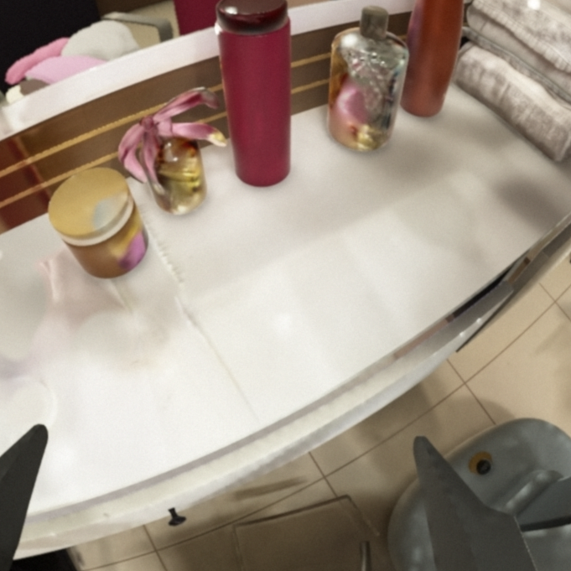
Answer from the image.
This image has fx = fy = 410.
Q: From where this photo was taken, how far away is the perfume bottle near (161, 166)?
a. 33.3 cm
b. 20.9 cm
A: a.
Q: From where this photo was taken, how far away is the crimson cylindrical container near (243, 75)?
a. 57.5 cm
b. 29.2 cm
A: b.
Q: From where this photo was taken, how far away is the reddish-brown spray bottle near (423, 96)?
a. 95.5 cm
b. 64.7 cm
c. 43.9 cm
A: c.
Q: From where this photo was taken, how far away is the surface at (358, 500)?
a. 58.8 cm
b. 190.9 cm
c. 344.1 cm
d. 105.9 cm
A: d.
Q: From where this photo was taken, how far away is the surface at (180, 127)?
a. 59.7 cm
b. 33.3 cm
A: b.
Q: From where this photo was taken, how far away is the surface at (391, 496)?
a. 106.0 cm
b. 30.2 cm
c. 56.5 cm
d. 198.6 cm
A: a.
